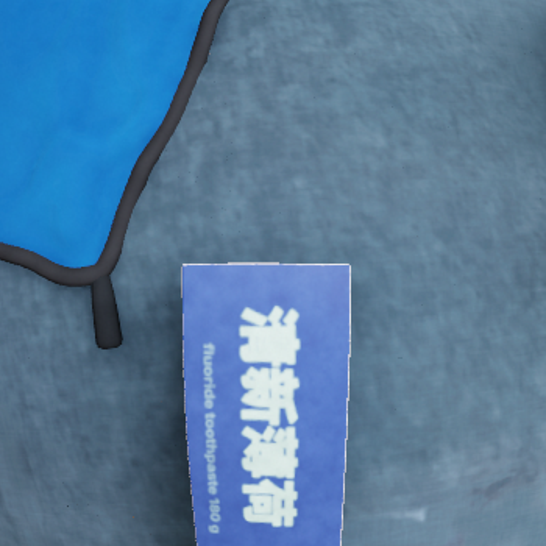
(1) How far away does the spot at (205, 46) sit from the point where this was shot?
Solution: From where the picture was taken, the spot at (205, 46) is about 18.8 cm away.
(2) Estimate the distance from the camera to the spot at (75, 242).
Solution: The distance between the lens and the spot at (75, 242) is 18.9 cm.
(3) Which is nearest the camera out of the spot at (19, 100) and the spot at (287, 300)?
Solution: The nearer to the camera, of the spot at (19, 100) and the spot at (287, 300), is the spot at (287, 300).
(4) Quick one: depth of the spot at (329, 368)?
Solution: The camera is separated from the spot at (329, 368) by 13.9 cm.
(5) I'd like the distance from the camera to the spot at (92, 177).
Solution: The camera sees the spot at (92, 177) at a depth of 18.8 cm.
